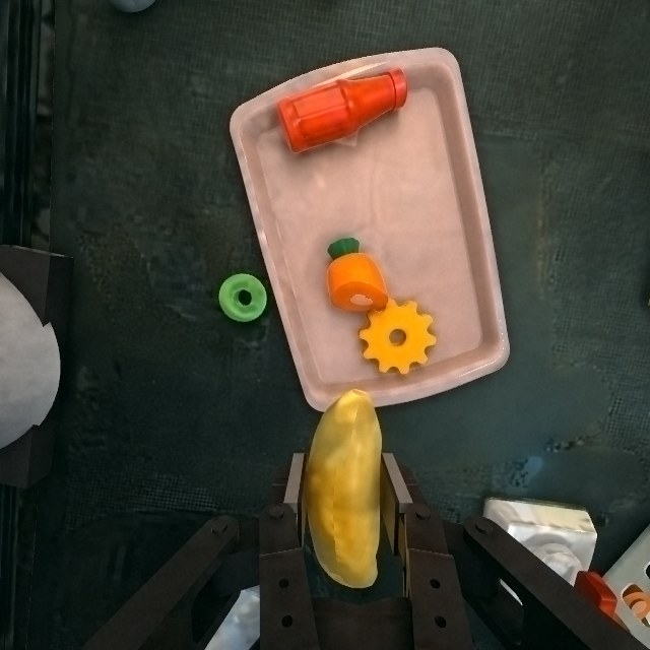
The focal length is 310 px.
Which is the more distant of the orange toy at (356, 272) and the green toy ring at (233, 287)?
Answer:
The green toy ring.
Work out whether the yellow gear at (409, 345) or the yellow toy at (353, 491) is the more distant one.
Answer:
The yellow gear.
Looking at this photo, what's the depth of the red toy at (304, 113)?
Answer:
0.180 metres.
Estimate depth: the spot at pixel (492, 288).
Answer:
0.212 metres.
